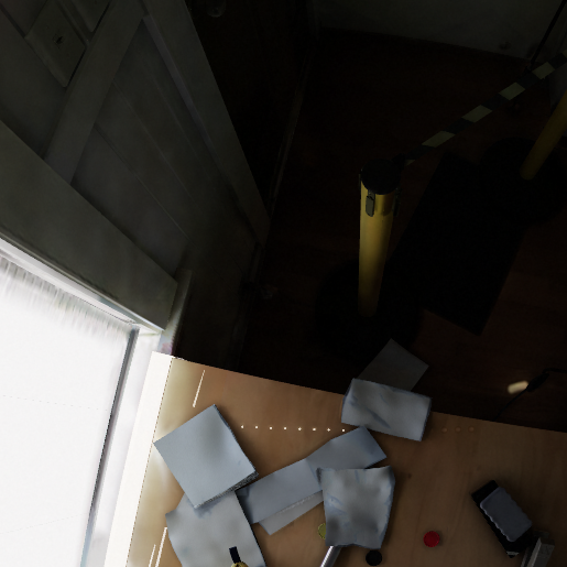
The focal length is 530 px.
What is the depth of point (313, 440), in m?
1.001
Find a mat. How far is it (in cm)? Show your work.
Position in the image: (440, 247)
Edges: (411, 216), (508, 265)
Size in pixels = √((508 − 411)² + (265 − 216)²) = 109 px
Real size ≈ 39.3 cm
Depth = focal length × real size ÷ size in pixels = 530 × 39.3 ÷ 109 = 191.1 cm
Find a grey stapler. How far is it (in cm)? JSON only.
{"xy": [533, 554], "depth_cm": 85.0}
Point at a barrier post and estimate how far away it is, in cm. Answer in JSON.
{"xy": [351, 329], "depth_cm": 173.8}
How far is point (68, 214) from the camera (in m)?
0.695
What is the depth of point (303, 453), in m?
0.997
